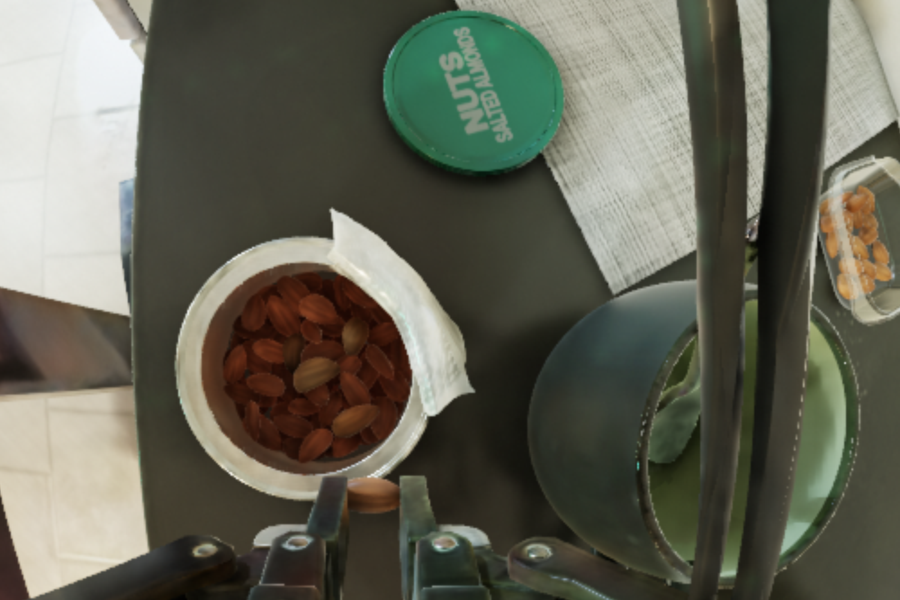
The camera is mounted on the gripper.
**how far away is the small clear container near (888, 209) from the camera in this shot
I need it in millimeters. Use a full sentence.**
The distance between the lens and the small clear container near (888, 209) is 239 millimetres.

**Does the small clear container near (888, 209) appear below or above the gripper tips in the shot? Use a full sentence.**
The small clear container near (888, 209) appears above the gripper tips in the shot.

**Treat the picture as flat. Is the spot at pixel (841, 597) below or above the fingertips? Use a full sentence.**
The spot at pixel (841, 597) appears below the fingertips in the picture.

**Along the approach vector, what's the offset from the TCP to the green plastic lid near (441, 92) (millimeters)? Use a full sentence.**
The green plastic lid near (441, 92) lies ahead of the gripper tips, along the gripper axis, by 104 millimetres.

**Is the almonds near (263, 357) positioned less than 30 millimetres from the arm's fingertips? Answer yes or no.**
No

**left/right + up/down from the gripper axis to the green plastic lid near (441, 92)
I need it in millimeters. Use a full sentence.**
The sideways and vertical offset from the gripper's axis to the green plastic lid near (441, 92) is 32 millimetres to the right and 147 millimetres up.

